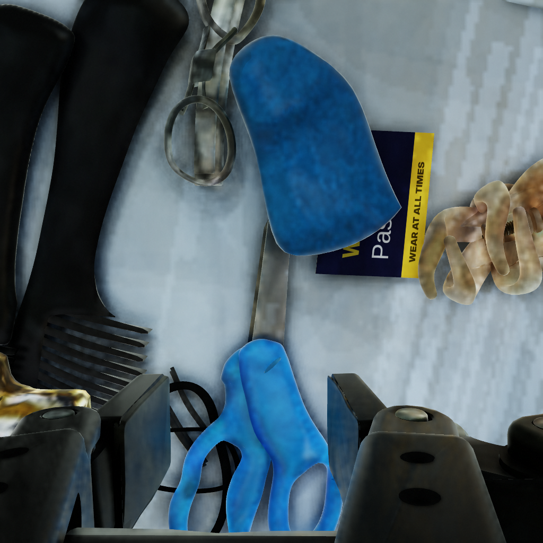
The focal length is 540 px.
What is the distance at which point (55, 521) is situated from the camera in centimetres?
4.0

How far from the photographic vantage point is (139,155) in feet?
0.620

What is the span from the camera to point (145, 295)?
195mm

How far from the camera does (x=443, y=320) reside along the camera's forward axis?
198mm

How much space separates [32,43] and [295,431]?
157 mm

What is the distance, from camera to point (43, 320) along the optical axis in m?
0.190

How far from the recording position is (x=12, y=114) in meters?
0.178

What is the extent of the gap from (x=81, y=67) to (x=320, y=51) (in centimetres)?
8.1

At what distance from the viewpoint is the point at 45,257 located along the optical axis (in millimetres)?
189

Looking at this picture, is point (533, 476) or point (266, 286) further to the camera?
point (266, 286)

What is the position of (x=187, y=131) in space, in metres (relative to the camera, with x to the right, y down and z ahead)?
(-0.029, -0.049, 0.188)

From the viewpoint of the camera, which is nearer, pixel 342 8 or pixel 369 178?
pixel 369 178

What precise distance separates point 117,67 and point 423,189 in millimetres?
112

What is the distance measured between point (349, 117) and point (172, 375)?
0.109m

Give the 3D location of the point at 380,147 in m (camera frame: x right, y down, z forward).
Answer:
(0.037, -0.042, 0.185)

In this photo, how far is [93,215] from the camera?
7.28 inches

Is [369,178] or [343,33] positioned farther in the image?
[343,33]
